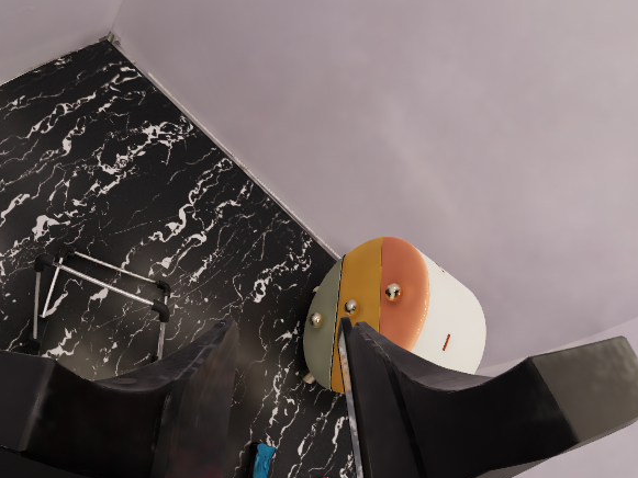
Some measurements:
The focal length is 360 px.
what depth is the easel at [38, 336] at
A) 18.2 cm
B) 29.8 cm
B
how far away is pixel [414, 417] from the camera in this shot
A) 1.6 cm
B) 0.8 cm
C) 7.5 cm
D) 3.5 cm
C
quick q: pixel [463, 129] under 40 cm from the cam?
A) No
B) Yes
A
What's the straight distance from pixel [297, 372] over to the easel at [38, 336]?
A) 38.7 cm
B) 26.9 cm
A
